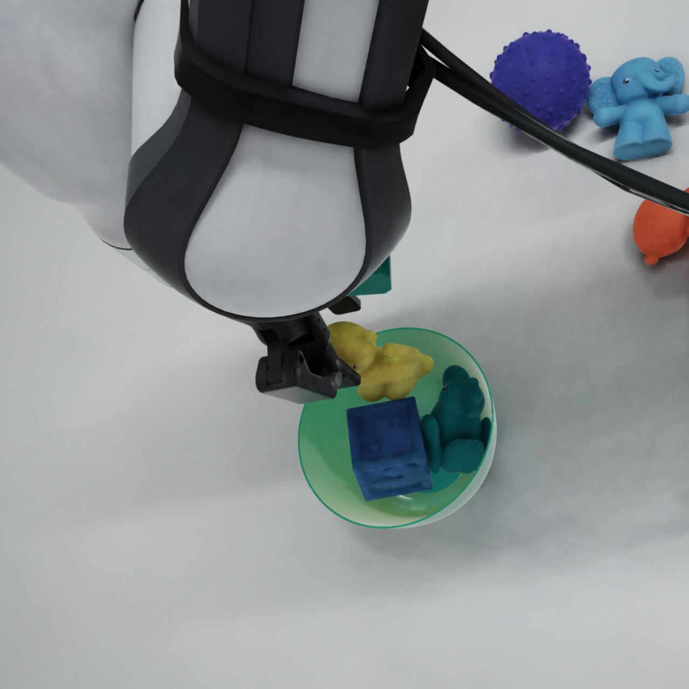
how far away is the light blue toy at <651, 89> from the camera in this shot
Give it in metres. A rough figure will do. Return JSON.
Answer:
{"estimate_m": 0.65}
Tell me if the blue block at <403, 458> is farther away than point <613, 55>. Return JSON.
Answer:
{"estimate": false}
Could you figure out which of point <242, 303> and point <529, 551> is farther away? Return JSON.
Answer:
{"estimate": "point <529, 551>"}
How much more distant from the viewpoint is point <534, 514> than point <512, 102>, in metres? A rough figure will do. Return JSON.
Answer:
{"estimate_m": 0.35}
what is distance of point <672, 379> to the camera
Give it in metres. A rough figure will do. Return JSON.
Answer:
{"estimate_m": 0.59}
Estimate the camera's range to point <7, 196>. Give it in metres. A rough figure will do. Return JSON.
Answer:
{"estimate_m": 1.04}
